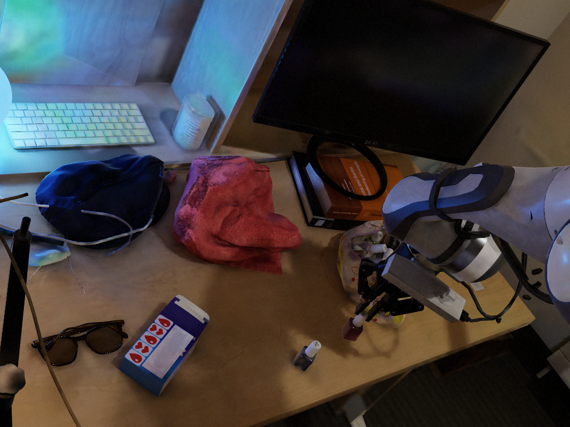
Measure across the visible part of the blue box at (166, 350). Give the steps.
Physical size ~ 3.5 cm
Edge pixels: (159, 344), (177, 358)
Size in the image = sqrt((177 - 159)**2 + (358 - 344)**2) = 23 px
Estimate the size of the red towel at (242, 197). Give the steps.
Physical size ~ 20.6 cm
Edge pixels: (232, 266), (249, 158)
Size in the image = sqrt((249 - 232)**2 + (266 - 158)**2) = 109 px
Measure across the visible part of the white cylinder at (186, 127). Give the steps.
Physical size ~ 7.1 cm
Edge pixels: (174, 122), (204, 136)
Size in the image = sqrt((204 - 174)**2 + (136 - 122)**2) = 33 px
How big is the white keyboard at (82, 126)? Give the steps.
Physical size ~ 27.7 cm
Edge pixels: (5, 126), (147, 126)
Size in the image = 147 - 5 = 142 px
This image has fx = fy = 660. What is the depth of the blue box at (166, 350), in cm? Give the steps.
Depth = focal length * physical size / size in the image = 660 * 3.5 / 23 = 100.4 cm
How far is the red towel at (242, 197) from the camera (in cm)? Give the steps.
Depth = focal length * physical size / size in the image = 660 * 20.6 / 109 = 124.7 cm
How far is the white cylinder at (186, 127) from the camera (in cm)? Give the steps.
Depth = focal length * physical size / size in the image = 660 * 7.1 / 33 = 142.0 cm
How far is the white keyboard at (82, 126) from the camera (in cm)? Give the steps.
Depth = focal length * physical size / size in the image = 660 * 27.7 / 142 = 128.7 cm
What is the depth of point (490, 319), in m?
1.023
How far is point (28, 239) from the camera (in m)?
0.858
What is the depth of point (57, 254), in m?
1.062
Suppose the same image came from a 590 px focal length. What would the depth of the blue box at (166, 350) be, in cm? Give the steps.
Depth = focal length * physical size / size in the image = 590 * 3.5 / 23 = 89.8 cm
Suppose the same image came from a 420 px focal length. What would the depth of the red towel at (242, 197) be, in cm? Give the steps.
Depth = focal length * physical size / size in the image = 420 * 20.6 / 109 = 79.4 cm
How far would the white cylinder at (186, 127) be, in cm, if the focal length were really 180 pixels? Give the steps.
Depth = focal length * physical size / size in the image = 180 * 7.1 / 33 = 38.7 cm
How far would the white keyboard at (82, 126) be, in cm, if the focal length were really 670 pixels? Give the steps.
Depth = focal length * physical size / size in the image = 670 * 27.7 / 142 = 130.7 cm
